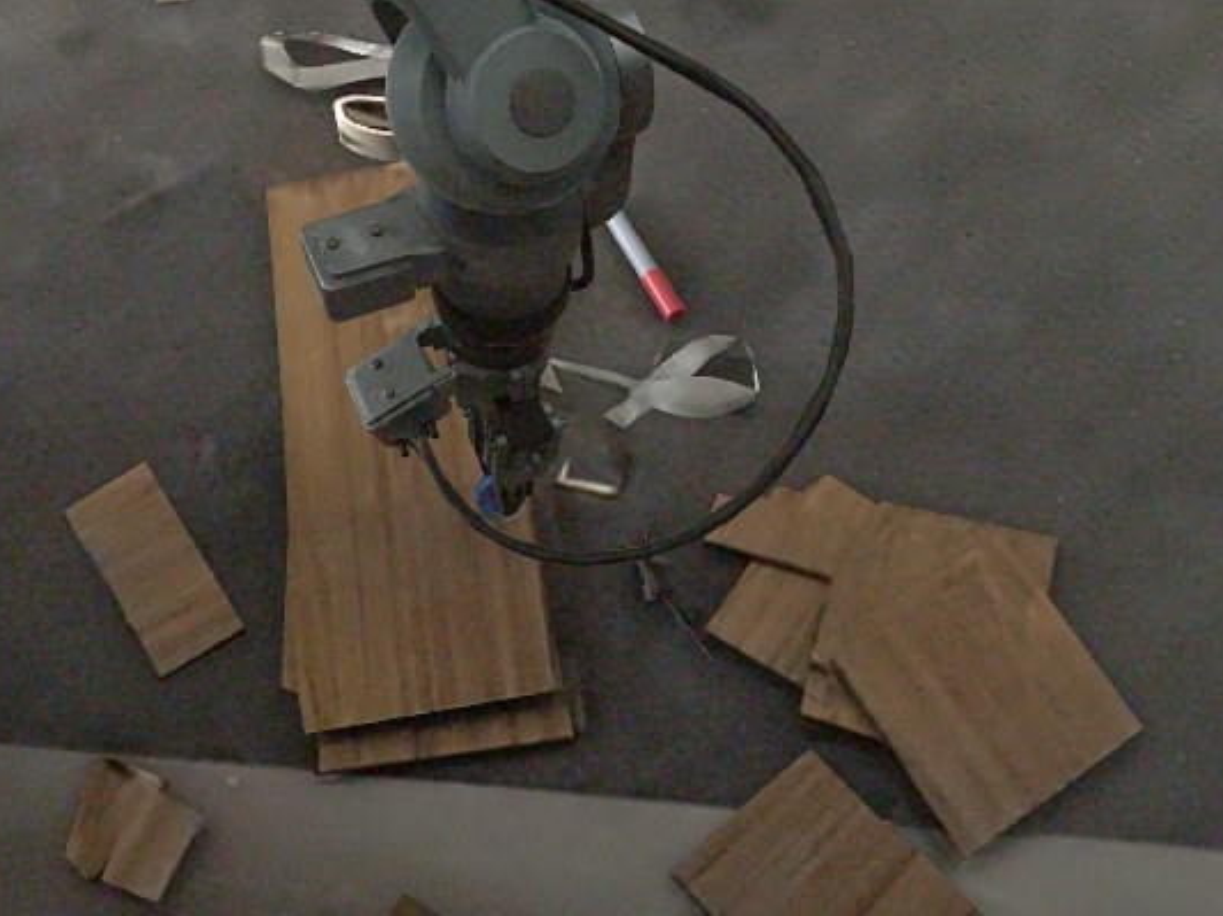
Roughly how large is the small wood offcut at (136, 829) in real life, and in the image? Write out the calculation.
Physical size: about 6.4 cm
Edge pixels: (118, 885), (155, 776)
Apparent size = sqrt((155 - 118)^2 + (885 - 776)^2) = 115 px
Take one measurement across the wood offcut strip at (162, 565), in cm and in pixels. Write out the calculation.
Physical size: about 6.3 cm
Edge pixels: (110, 596), (196, 546)
Apparent size = sqrt((196 - 110)^2 + (596 - 546)^2) = 99 px
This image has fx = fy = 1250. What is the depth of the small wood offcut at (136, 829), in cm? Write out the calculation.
Distance = focal length * physical size / apparent size = 1250 * 6.4 / 115 = 69.6 cm
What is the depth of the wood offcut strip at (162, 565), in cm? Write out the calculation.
Distance = focal length * physical size / apparent size = 1250 * 6.3 / 99 = 79.5 cm
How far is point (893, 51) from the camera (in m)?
1.092
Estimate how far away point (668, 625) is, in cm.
79.7
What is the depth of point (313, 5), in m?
1.154
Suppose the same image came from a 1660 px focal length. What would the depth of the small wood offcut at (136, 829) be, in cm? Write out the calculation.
Distance = focal length * physical size / apparent size = 1660 * 6.4 / 115 = 92.4 cm
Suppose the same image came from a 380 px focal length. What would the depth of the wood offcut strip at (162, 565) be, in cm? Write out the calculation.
Distance = focal length * physical size / apparent size = 380 * 6.3 / 99 = 24.2 cm
